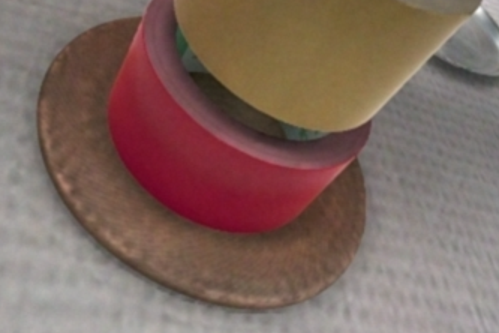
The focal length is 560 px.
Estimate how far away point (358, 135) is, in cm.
22.2
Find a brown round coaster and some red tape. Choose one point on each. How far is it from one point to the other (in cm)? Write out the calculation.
Brown round coaster: pixel (200, 267), depth ~ 20.5 cm
Red tape: pixel (250, 174), depth ~ 19.3 cm
Difference in the image plane ~ 4.0 cm
Depth difference = 20.5 - 19.3 = 1.2 cm
Total distance = sqrt(difference in the image plane**2 + depth difference**2) = sqrt(4.0**2 + 1.2**2) = 4.2 cm
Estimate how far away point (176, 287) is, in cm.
19.7
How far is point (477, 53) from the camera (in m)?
0.453
